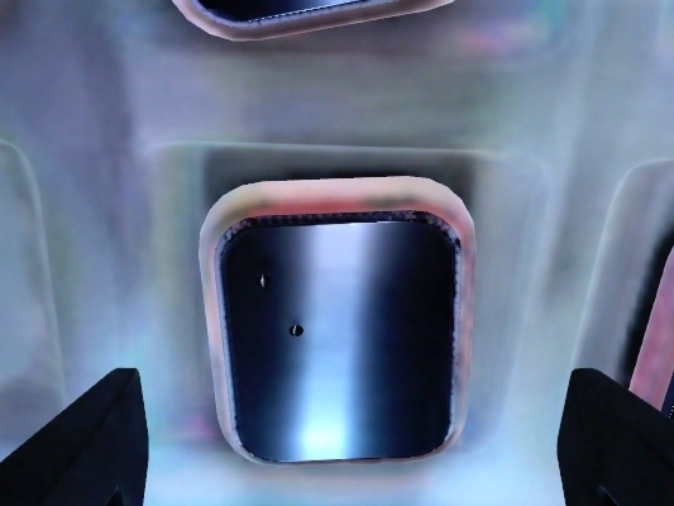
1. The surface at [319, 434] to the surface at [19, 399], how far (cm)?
4.9
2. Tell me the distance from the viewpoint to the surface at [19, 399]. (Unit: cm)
13.5
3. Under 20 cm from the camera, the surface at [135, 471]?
Yes.
